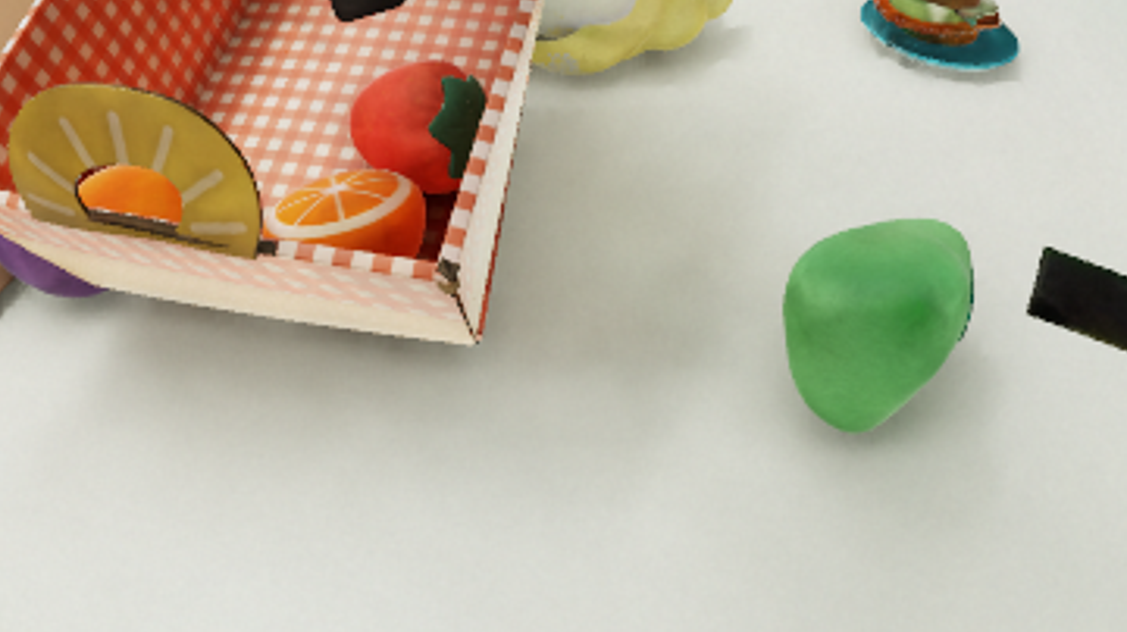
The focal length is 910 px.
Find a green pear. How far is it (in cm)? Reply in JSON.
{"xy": [900, 323], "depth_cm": 24.3}
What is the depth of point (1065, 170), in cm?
40.9
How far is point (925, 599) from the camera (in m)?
0.23
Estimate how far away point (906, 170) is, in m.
0.41
